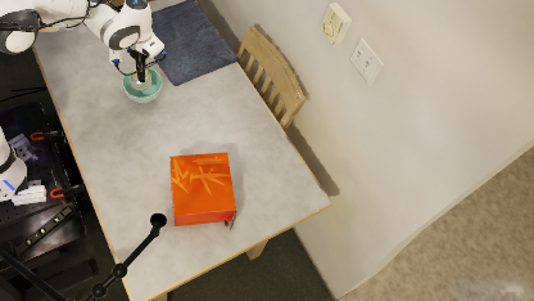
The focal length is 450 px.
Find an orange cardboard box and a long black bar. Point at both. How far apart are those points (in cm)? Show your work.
Orange cardboard box: pixel (209, 176), depth ~ 148.9 cm
Long black bar: pixel (64, 216), depth ~ 146.2 cm
Offset across the image ~ 49.0 cm
Depth offset = 148.9 - 146.2 = 2.7 cm
Straight-line distance = sqrt(offset across the image**2 + depth offset**2) = sqrt(49.0**2 + 2.7**2) = 49.1 cm
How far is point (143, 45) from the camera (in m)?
1.475
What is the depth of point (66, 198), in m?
1.515
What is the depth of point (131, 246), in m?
1.428
